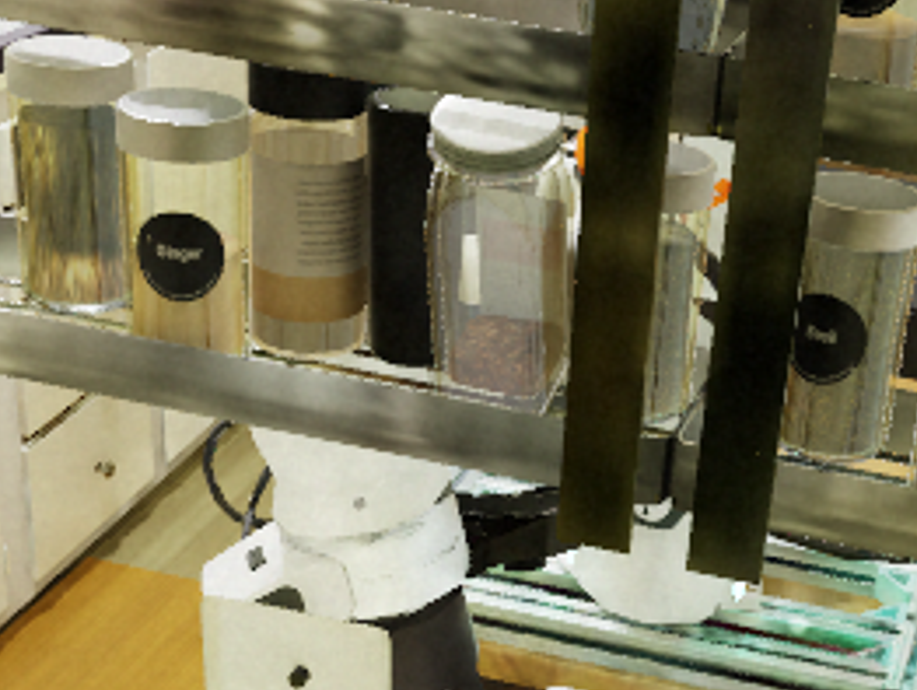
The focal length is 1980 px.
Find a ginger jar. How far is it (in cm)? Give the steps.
Pixel: (211, 285)
Edges: (183, 87), (183, 343)
Span in pixels = 343 - 87 = 256 px
True span ~ 8.6 cm
Depth = focal length * true span / span in pixels = 1980 * 8.6 / 256 = 66.5 cm
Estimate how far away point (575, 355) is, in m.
0.64
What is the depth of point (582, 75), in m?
0.59
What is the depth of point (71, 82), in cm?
68.4
